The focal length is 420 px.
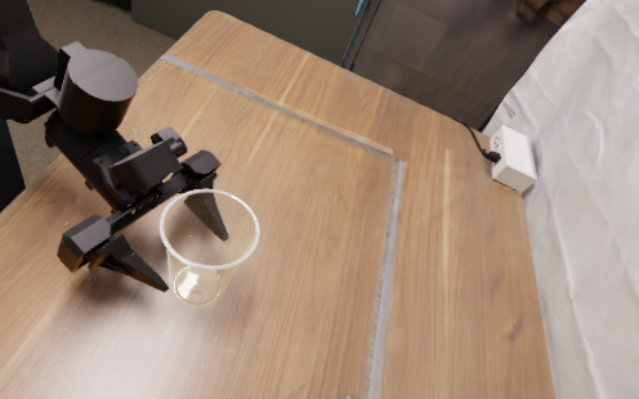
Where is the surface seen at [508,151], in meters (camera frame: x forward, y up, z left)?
(0.839, 0.097, -0.381)

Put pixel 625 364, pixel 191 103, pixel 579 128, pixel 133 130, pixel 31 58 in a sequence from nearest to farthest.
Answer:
1. pixel 31 58
2. pixel 625 364
3. pixel 133 130
4. pixel 191 103
5. pixel 579 128

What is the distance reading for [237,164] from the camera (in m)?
0.642

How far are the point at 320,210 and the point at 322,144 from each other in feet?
0.489

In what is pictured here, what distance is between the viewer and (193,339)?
460mm

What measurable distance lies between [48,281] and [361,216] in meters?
0.415

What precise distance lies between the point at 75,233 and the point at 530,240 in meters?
0.727

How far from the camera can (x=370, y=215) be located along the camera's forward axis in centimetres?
66.7

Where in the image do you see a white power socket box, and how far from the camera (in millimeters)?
(504, 146), 852 millimeters

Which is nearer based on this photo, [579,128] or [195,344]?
[195,344]

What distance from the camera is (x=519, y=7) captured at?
1.838 metres

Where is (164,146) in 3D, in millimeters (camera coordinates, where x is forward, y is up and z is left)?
(407, 51, 149)

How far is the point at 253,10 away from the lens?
2.030m

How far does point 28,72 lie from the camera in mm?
409

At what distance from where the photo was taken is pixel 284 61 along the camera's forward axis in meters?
0.858

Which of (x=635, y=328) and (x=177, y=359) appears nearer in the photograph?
(x=177, y=359)

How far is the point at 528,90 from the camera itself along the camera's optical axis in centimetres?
96.2

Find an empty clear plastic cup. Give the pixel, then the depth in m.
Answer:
[222, 222], 0.468 m

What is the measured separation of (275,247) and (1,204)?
0.509 meters
